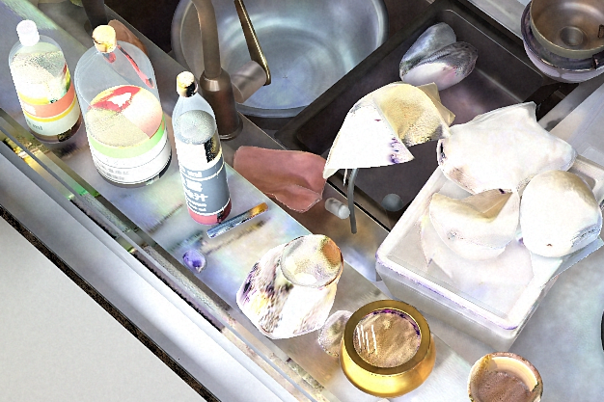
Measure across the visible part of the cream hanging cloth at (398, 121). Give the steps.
True span ≈ 16.8 cm
Endpoints: (327, 158), (440, 101)
Span in pixels = √((440 - 327)² + (158 - 101)²) = 127 px
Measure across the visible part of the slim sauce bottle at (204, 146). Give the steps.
True span ≈ 5.4 cm
Endpoints: (177, 152), (220, 143)
Span in pixels = √((220 - 177)² + (152 - 143)²) = 44 px
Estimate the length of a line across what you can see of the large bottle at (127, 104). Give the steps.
True span ≈ 9.7 cm
Endpoints: (83, 115), (158, 97)
Span in pixels = √((158 - 83)² + (115 - 97)²) = 77 px
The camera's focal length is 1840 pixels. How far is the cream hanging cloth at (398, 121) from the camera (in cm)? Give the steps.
Depth = focal length · true span / span in pixels = 1840 · 16.8 / 127 = 243.4 cm
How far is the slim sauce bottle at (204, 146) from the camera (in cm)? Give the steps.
Depth = focal length · true span / span in pixels = 1840 · 5.4 / 44 = 225.8 cm
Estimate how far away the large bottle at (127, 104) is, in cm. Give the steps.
Depth = focal length · true span / span in pixels = 1840 · 9.7 / 77 = 231.8 cm
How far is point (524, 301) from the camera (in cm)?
230.2
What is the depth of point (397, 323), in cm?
219.4
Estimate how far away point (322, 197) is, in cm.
252.0
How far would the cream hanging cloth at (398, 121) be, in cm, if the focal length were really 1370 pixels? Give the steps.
Depth = focal length · true span / span in pixels = 1370 · 16.8 / 127 = 181.2 cm
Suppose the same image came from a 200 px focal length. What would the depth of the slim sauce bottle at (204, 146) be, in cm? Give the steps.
Depth = focal length · true span / span in pixels = 200 · 5.4 / 44 = 24.5 cm
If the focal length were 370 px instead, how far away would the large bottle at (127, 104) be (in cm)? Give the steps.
Depth = focal length · true span / span in pixels = 370 · 9.7 / 77 = 46.6 cm
